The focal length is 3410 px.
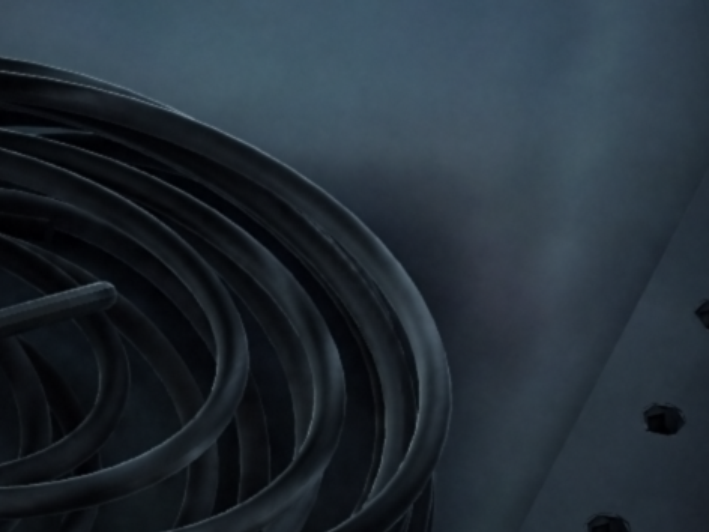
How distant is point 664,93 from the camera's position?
2.017 ft

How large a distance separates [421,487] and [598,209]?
0.110m

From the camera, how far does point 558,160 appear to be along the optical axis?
0.602 m

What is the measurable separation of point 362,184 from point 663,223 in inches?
2.08

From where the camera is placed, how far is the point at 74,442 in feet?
1.701

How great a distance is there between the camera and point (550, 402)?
22.14 inches

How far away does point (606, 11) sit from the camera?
629mm

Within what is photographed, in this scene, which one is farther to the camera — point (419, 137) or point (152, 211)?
point (419, 137)

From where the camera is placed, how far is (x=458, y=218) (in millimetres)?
590

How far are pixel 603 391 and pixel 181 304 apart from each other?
0.073 meters

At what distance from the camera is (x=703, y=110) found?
61.2 centimetres

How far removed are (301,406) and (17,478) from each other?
0.147 ft

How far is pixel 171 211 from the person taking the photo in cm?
54.0

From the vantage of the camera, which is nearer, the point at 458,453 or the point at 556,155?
the point at 458,453

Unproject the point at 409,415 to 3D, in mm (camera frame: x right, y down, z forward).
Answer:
(8, 22, 511)

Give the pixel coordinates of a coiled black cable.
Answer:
(184, 235)

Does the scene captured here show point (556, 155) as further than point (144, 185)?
Yes

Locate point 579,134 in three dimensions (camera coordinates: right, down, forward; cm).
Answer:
(4.0, -2.3, 60.6)
